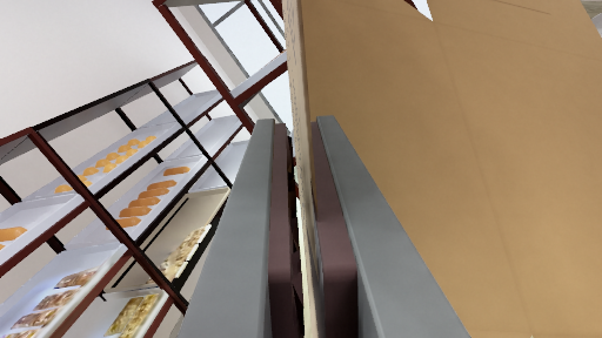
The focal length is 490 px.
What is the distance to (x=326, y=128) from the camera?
8.5 cm

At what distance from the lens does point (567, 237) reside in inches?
7.80

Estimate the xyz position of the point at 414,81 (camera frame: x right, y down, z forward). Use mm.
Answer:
(52, -40, 225)

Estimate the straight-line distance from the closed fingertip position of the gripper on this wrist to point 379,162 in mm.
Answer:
97

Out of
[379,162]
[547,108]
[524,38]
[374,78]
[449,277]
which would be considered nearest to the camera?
[449,277]

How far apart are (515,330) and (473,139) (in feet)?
0.275

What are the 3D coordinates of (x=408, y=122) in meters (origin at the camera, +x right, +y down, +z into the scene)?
(0.045, -0.020, 0.208)

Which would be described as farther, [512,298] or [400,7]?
[400,7]

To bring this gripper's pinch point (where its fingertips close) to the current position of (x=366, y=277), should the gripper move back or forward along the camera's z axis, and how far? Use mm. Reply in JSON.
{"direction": "back", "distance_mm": 56}

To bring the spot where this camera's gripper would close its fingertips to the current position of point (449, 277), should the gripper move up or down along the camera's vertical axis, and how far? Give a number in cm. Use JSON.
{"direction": "down", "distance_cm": 3.7}

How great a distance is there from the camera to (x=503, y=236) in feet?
0.617

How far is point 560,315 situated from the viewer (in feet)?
0.574

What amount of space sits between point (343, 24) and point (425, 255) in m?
0.120

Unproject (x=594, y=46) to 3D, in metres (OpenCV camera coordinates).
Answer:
(0.177, -0.074, 0.296)

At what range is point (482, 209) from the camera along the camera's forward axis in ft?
0.631

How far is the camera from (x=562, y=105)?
251 mm

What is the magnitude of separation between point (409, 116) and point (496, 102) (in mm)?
54

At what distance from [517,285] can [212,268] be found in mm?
162

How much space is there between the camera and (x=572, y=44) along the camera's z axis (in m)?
0.290

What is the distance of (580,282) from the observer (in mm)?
187

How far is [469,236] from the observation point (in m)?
0.182

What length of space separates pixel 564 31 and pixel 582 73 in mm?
37

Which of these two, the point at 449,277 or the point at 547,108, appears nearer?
the point at 449,277

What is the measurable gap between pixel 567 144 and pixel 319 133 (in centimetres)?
19.3

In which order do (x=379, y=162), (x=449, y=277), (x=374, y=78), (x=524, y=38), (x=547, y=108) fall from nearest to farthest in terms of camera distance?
(x=449, y=277) < (x=379, y=162) < (x=374, y=78) < (x=547, y=108) < (x=524, y=38)

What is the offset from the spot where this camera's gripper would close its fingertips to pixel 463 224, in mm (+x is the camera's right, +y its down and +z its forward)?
(62, 21, 88)

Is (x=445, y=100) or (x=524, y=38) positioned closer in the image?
(x=445, y=100)
